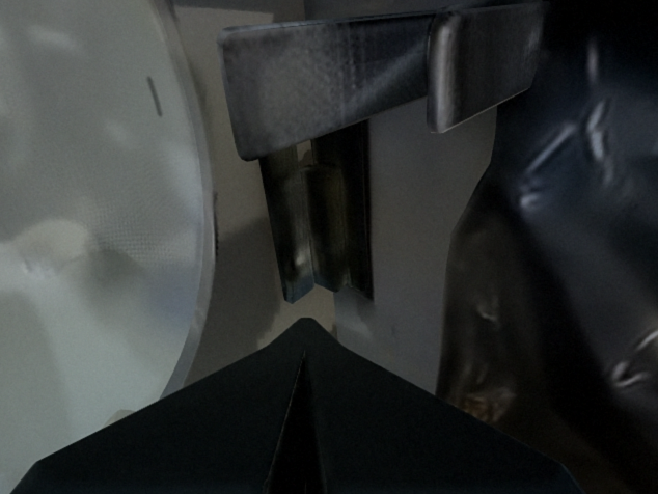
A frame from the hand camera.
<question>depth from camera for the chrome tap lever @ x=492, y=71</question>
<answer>around 11.1cm</answer>
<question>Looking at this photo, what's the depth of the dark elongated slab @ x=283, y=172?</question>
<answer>around 25.2cm</answer>
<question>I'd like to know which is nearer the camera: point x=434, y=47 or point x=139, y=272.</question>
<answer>point x=434, y=47</answer>
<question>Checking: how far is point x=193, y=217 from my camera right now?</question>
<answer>around 25.0cm</answer>
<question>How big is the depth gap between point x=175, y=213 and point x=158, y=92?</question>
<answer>around 3.5cm</answer>
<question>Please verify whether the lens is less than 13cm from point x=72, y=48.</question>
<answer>no</answer>
